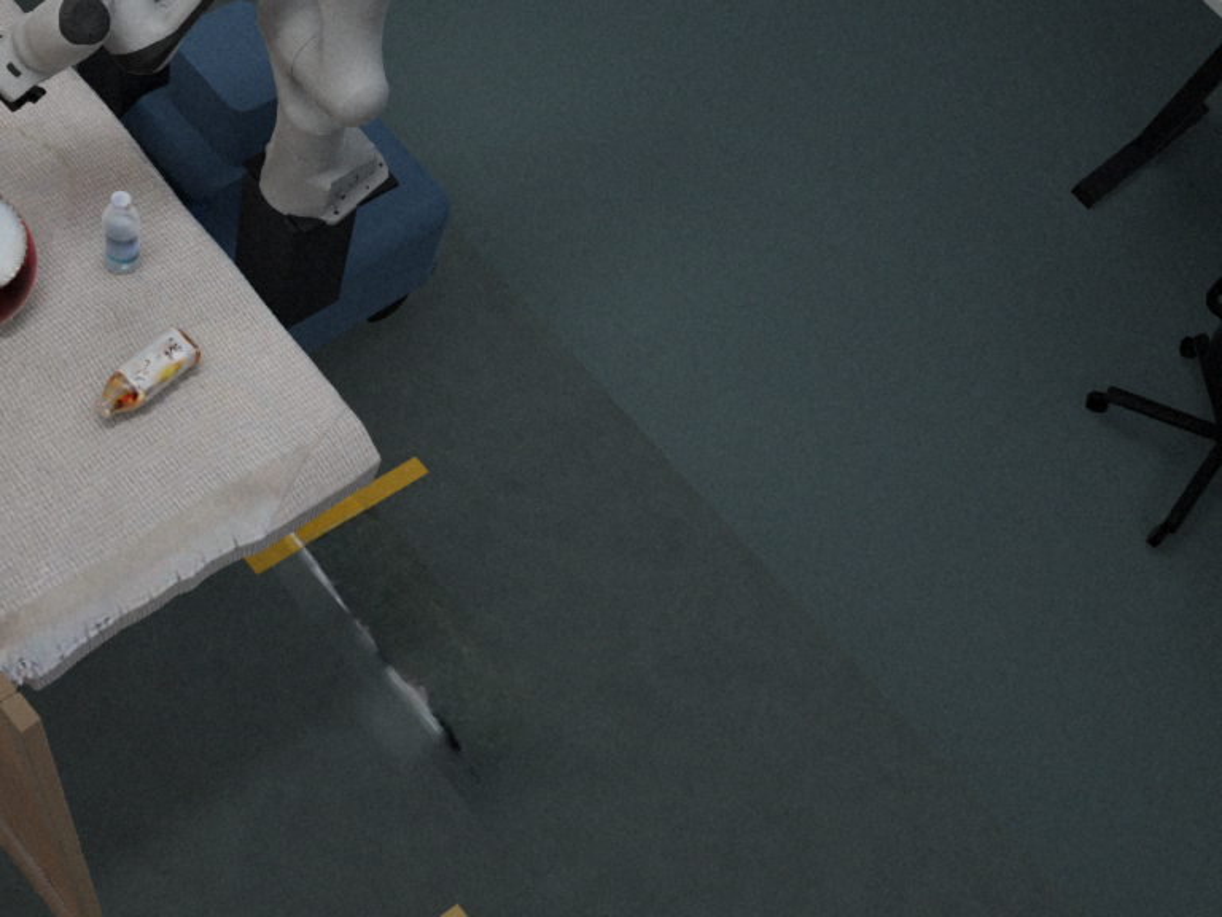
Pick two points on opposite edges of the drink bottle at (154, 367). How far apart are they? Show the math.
True size ≈ 15.8 cm
Edge pixels: (109, 401), (192, 339)
Size in pixels = √((192 − 109)² + (401 − 339)²) = 104 px
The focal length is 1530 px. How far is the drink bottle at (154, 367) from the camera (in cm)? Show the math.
Distance from the camera = focal length × true size / size in pixels = 1530 × 15.8 / 104 = 232.4 cm
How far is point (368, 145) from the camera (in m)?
2.604
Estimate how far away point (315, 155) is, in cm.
246.4
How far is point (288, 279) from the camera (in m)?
2.708
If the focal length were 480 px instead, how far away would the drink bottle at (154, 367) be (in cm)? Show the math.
Distance from the camera = focal length × true size / size in pixels = 480 × 15.8 / 104 = 72.9 cm
